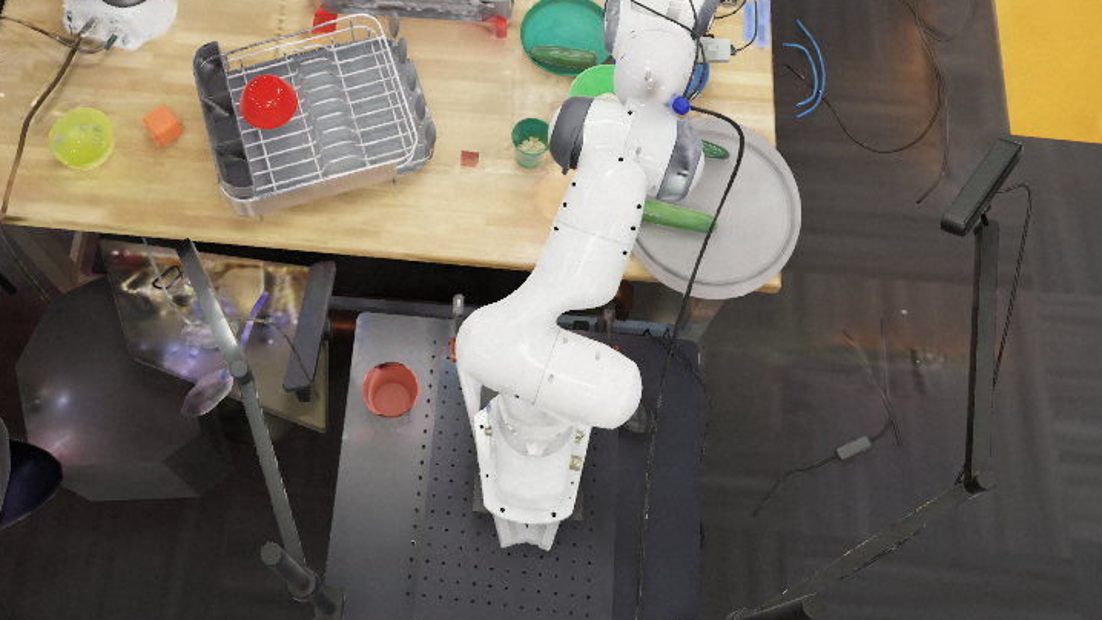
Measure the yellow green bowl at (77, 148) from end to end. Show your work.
True span ≈ 11.5 cm
Endpoints: (49, 138), (113, 138)
Span in pixels = 113 - 49 = 64 px
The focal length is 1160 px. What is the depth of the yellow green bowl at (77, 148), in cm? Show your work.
Depth = focal length * true span / span in pixels = 1160 * 11.5 / 64 = 208.4 cm
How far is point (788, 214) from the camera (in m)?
2.096
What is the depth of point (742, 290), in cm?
202.8
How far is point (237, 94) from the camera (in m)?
2.197
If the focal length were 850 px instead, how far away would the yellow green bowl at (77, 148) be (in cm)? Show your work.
Depth = focal length * true span / span in pixels = 850 * 11.5 / 64 = 152.7 cm
